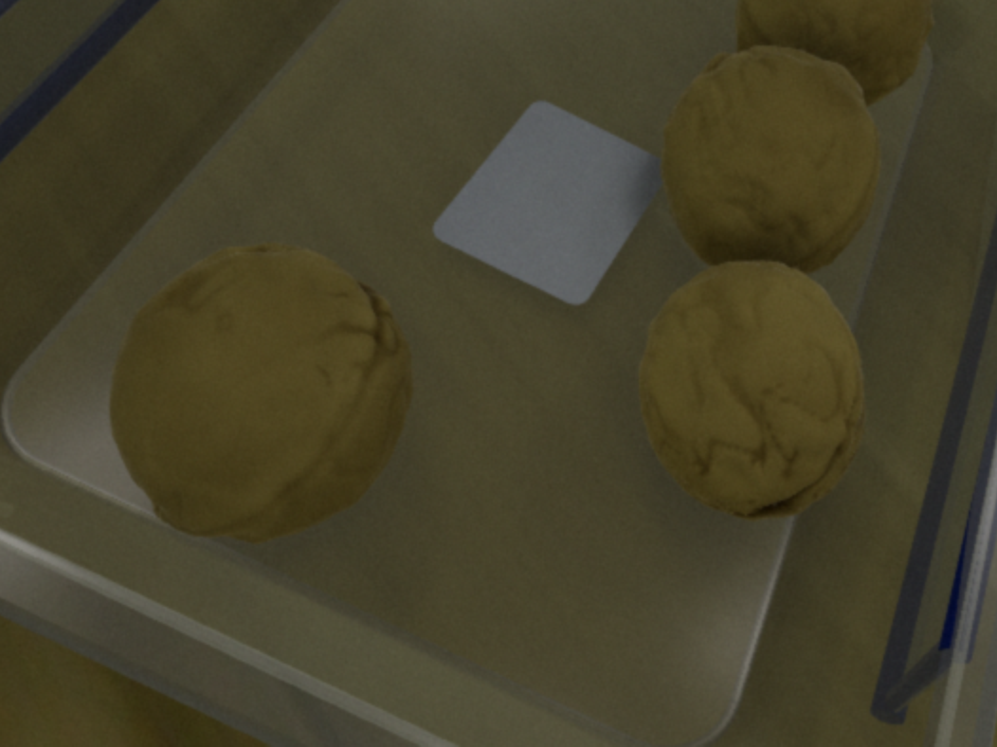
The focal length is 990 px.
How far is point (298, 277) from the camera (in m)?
0.124
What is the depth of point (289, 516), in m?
0.127
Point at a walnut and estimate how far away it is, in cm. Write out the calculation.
Position in the image: (734, 363)
Edge pixels: (743, 261), (760, 519)
Apparent span = √((760 − 743)² + (519 − 261)²) = 259 px
Physical span ≈ 3.9 cm
Distance from the camera = focal length × physical span ÷ apparent span = 990 × 3.9 ÷ 259 = 14.9 cm
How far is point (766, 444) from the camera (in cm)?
13.7
